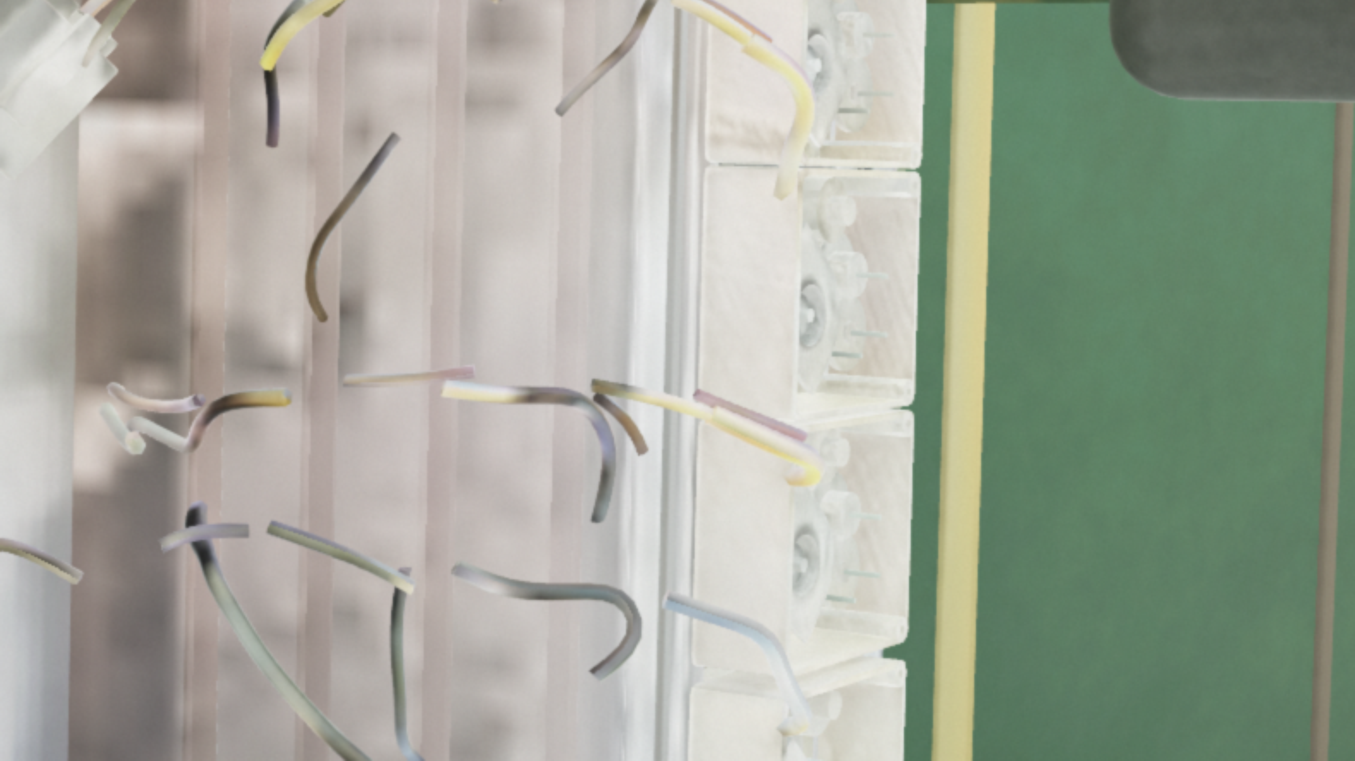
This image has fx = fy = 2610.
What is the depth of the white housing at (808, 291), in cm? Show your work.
True size ≈ 5.0 cm
Opposite edges: (805, 419), (812, 168)
Size in the image = √((812 - 805)² + (419 - 168)²) = 251 px
Distance = focal length · true size / size in the image = 2610 · 5.0 / 251 = 52.0 cm
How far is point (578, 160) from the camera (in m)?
0.51
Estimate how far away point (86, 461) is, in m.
0.56
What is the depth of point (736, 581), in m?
0.51
